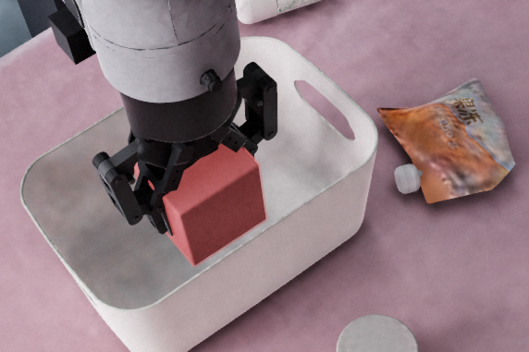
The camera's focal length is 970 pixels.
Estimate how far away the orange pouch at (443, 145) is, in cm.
77.6
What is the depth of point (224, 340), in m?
0.738
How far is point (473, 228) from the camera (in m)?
0.772
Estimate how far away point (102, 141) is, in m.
0.746
